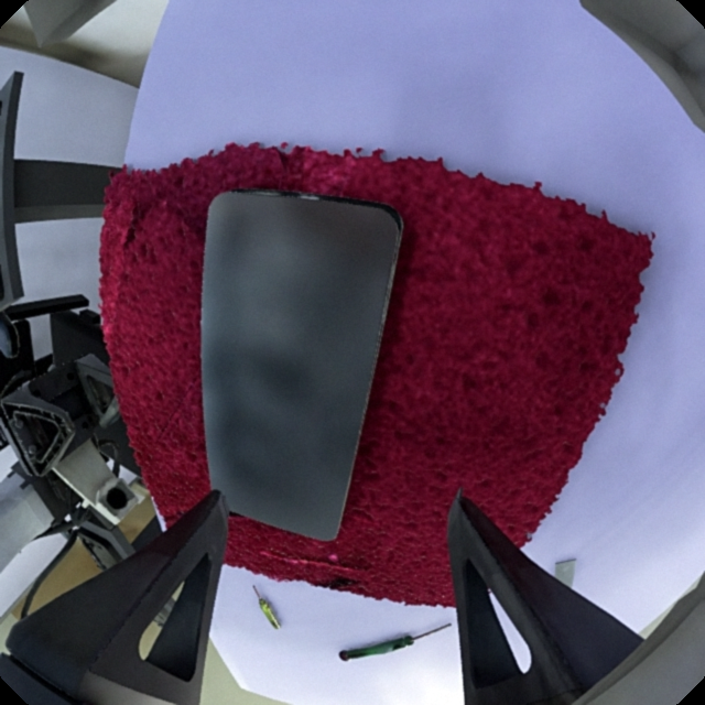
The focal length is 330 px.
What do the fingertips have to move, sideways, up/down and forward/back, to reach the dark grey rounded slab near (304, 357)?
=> 1.4 centimetres left, then 3.0 centimetres up, then 4.6 centimetres forward
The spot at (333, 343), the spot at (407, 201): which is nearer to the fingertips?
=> the spot at (333, 343)
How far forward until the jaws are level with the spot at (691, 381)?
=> ~3.0 centimetres
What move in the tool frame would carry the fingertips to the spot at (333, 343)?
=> 0.3 centimetres left, then 3.6 centimetres up, then 4.5 centimetres forward
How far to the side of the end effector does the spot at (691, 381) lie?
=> 18.5 centimetres right
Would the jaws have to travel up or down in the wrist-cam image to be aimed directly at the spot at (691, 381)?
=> up
